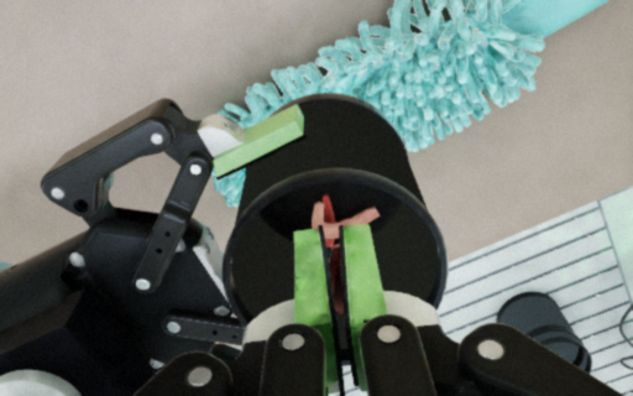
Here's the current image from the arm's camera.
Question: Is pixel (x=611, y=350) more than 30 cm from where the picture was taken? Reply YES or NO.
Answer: YES

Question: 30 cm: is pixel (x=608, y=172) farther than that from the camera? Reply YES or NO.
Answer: YES

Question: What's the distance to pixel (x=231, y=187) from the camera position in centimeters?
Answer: Roughly 46.8 cm

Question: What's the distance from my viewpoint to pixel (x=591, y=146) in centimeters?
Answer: Roughly 51.5 cm

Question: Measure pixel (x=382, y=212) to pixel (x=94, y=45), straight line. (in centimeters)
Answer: Roughly 29.8 cm

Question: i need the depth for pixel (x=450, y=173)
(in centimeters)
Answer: Roughly 52.3 cm

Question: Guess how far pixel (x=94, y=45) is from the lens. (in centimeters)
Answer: Roughly 46.8 cm

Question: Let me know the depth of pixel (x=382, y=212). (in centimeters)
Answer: Roughly 29.8 cm

